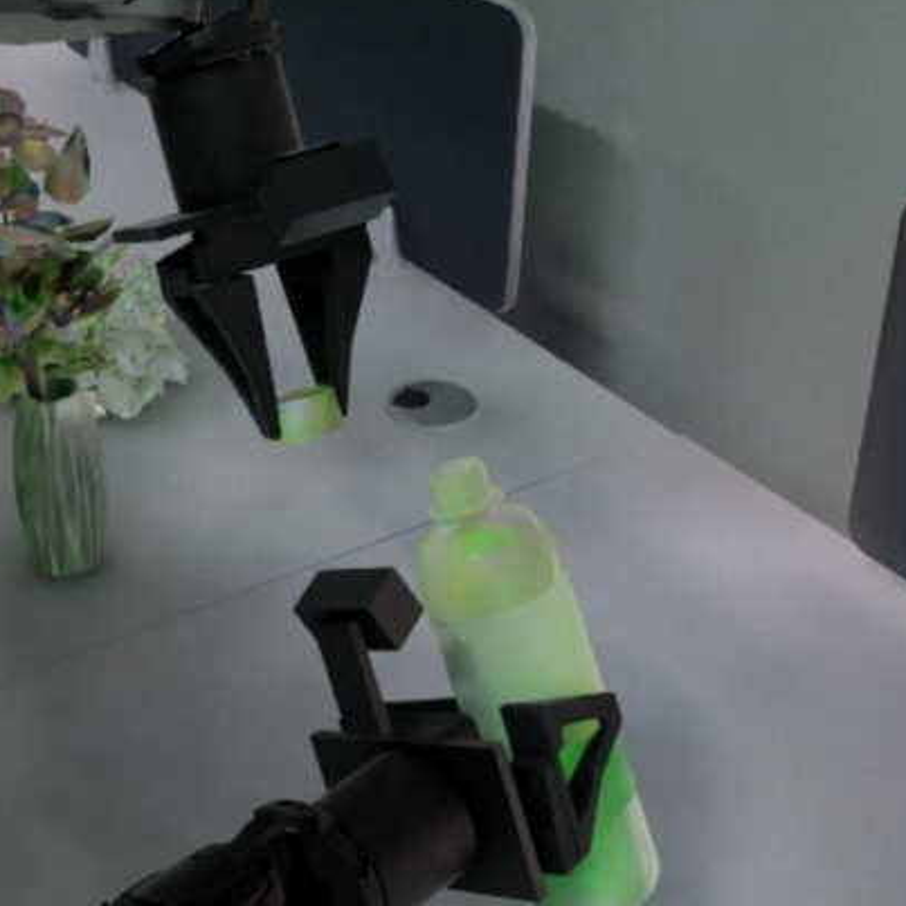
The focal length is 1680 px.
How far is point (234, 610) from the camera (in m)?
1.020
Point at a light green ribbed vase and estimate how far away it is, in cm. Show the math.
Pixel: (50, 457)
Edges: (60, 375), (60, 575)
Size in pixels = 575 - 375 = 200 px
Real size ~ 12.7 cm
Distance = focal length * real size / size in pixels = 1680 * 12.7 / 200 = 106.7 cm
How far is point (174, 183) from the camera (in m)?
0.689
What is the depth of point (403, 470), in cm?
115.0
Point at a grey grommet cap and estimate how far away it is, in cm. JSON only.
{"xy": [448, 408], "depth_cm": 121.8}
